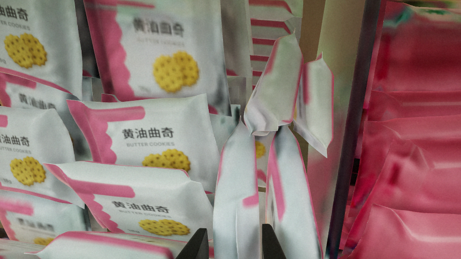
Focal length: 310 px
what in-plane offset gets the end effector aligned with pixel (x=73, y=16) in the wrist cam view
=> Go 2.8 in to the left and 2.8 in up.
With depth held fixed, what translation aligns the gripper with pixel (x=77, y=245)?
=> Correction is 2.6 in to the left and 0.4 in down.
Estimate how far pixel (x=68, y=154) sits to the left or right of the gripper tips.
=> Looks like 3.5 in to the left.
Estimate the camera's range to pixel (x=73, y=16).
=> Looks like 5.4 in.
How far forward, along the gripper's axis, is pixel (x=68, y=154) from the tips of the jaws?
=> Looks like 2.0 in.
